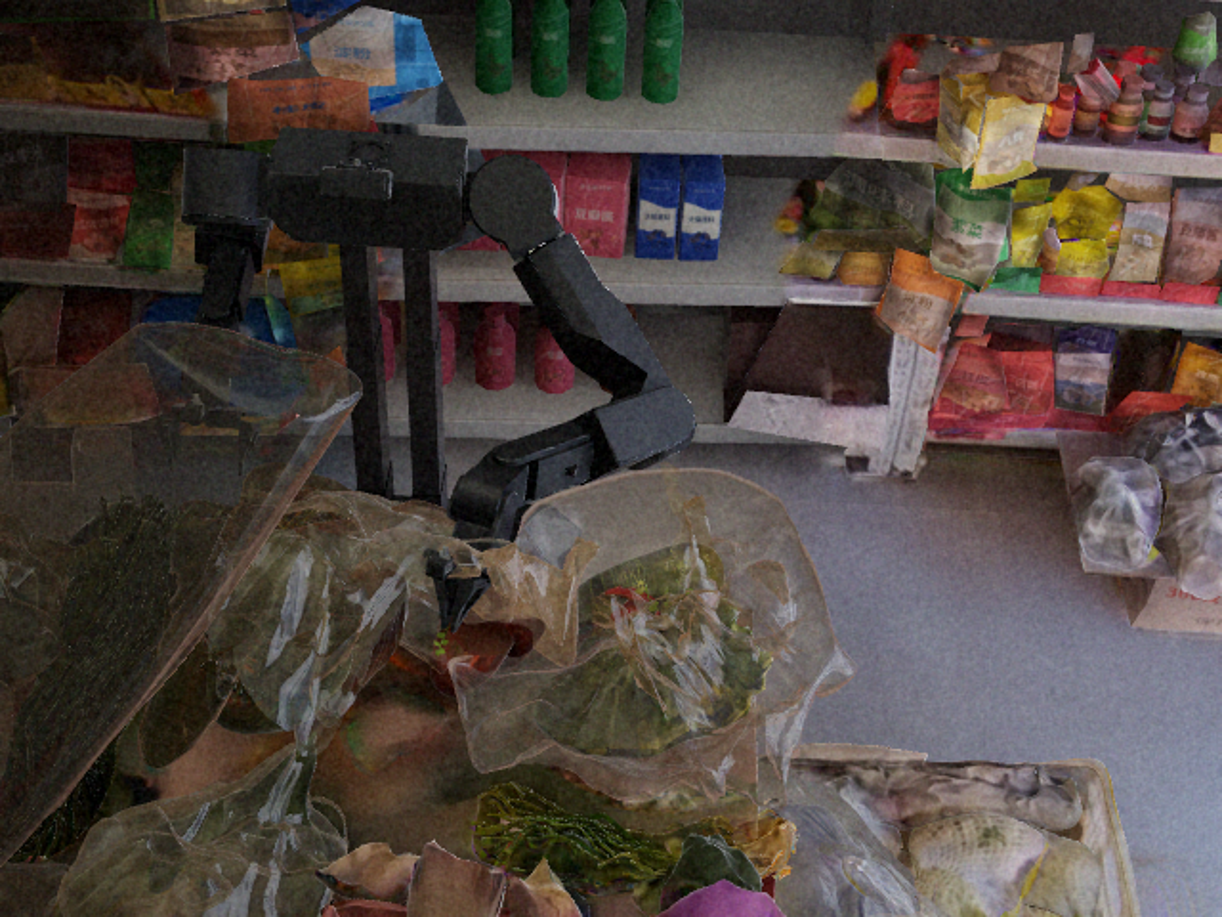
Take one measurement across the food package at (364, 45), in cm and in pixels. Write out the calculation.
Real size ≈ 16.8 cm
Edges: (352, 11), (383, 95)
Size in pixels = √((383 - 352)² + (95 - 11)²) = 90 px
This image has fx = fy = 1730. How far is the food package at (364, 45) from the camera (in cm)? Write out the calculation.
Depth = focal length × real size / size in pixels = 1730 × 16.8 / 90 = 322.9 cm
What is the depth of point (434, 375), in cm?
272.5
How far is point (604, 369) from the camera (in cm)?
241.4
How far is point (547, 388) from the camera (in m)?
3.788
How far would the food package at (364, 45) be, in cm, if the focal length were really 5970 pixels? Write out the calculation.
Depth = focal length × real size / size in pixels = 5970 × 16.8 / 90 = 1114.4 cm
